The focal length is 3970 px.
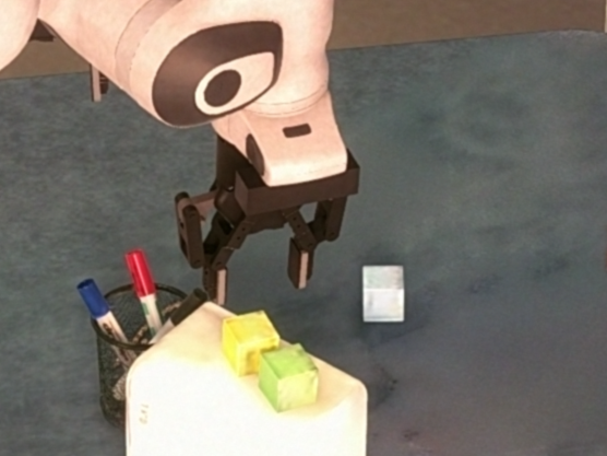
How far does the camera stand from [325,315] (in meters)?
3.429

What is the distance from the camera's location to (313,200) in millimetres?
2976

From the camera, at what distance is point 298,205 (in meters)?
2.973

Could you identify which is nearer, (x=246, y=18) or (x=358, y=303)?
(x=246, y=18)

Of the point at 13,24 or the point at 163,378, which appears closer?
the point at 13,24

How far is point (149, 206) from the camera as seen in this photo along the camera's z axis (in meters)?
3.561

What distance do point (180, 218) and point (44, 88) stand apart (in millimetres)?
697

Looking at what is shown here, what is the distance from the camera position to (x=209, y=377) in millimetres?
3151

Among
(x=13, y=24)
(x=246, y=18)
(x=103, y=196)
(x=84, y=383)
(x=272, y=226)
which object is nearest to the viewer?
(x=13, y=24)

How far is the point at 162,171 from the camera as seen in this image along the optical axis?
11.825ft

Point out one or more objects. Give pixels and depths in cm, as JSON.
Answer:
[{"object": "yellow cube", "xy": [240, 346], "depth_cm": 313.2}, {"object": "pen cup", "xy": [108, 404], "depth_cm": 332.8}, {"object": "green cube", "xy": [284, 389], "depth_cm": 310.8}]

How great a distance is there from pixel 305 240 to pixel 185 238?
0.100 meters

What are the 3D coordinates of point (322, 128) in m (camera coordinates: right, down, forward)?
(0.014, -0.074, 2.959)

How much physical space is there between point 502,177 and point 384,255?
0.519 ft

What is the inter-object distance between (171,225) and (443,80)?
0.335m

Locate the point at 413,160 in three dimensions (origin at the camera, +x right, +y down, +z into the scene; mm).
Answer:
(100, -62, 3613)

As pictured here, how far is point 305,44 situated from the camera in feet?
9.596

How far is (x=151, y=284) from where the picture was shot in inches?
129.73
